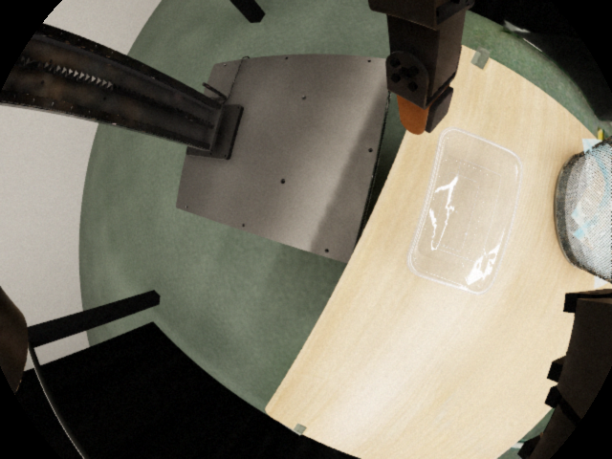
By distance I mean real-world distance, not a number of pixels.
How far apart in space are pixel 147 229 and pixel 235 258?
0.820 metres

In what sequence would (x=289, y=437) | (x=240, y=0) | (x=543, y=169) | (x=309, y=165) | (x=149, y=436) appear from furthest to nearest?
1. (x=289, y=437)
2. (x=240, y=0)
3. (x=149, y=436)
4. (x=309, y=165)
5. (x=543, y=169)

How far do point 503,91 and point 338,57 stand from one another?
16.96 inches

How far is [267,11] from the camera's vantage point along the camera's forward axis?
975mm

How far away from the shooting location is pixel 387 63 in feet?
0.235

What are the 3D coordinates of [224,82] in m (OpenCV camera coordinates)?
(-0.267, -0.480, 0.616)

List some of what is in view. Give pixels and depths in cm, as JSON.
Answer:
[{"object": "dark grey mesh trash bin", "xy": [559, 230], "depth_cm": 19.6}]

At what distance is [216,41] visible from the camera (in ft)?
3.627

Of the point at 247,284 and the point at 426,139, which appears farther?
the point at 247,284

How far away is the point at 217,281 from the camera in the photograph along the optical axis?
1.163 metres

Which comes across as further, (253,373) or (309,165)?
(253,373)

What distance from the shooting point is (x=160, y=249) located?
132.4cm

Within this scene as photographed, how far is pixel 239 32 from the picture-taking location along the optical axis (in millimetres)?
1044

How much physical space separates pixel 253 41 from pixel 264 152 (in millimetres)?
1015

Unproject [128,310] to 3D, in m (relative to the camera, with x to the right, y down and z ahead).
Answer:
(-1.137, 0.518, 1.111)

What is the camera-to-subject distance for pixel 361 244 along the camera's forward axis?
30.8cm

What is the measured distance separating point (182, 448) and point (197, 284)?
947 mm

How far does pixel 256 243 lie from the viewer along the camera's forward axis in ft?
3.489
